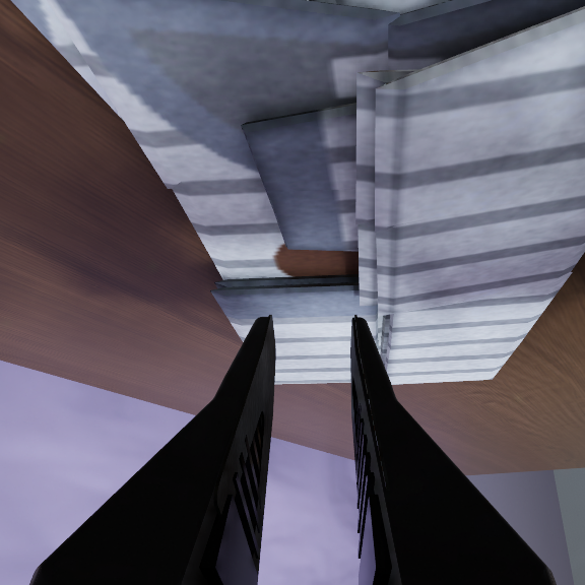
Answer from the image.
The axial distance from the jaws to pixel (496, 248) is 52 mm.
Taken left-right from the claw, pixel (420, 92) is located 25 mm right.
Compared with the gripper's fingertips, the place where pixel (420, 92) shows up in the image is higher.
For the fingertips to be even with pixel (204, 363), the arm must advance 136 mm.
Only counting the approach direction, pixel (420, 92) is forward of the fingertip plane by 24 mm.
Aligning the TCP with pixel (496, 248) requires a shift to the right.
